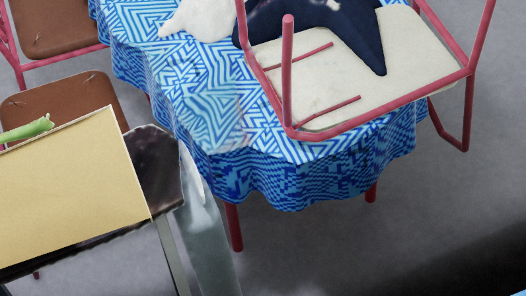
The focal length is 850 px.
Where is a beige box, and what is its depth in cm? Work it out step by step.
Position in the image: (78, 156)
Edge pixels: (30, 123), (74, 243)
Size in pixels = sqrt((74 - 30)^2 + (243 - 123)^2) = 128 px
True size ≈ 30.1 cm
Depth = focal length * true size / size in pixels = 850 * 30.1 / 128 = 199.9 cm
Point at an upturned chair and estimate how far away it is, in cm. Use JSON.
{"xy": [328, 100], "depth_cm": 221.3}
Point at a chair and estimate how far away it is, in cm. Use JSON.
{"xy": [52, 0], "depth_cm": 298.7}
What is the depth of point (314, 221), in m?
2.95
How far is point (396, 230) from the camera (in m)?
2.91
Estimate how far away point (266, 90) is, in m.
2.23
